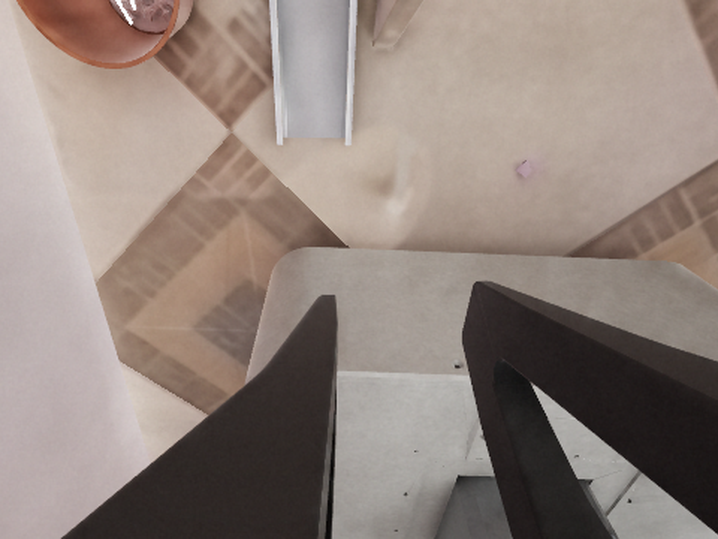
Query: camera to pixel <379, 346> distance pls
In centimetres, please. Digits only.
Result: 30.8
Query: What is the depth value of pixel <551, 393>, in centimetres? Digits only.
Result: 5.0
Query: Is it more than 62 centimeters from the camera to the reddish-brown tapered container at pixel <62, 26>? True or false?
Result: False
Query: camera distance: pixel <640, 497> less than pixel <36, 0>? True or false?
Result: False
Query: Can you tell how far pixel <295, 114> is from the camera, in centimetres? Digits only.
Result: 42.1
Query: How far is pixel <560, 267> from me, looking through this camera, in centimetres? Digits only.
Result: 44.3
Query: what is distance of pixel <551, 294> to the camera
In centimetres, please. Digits only.
Result: 39.5
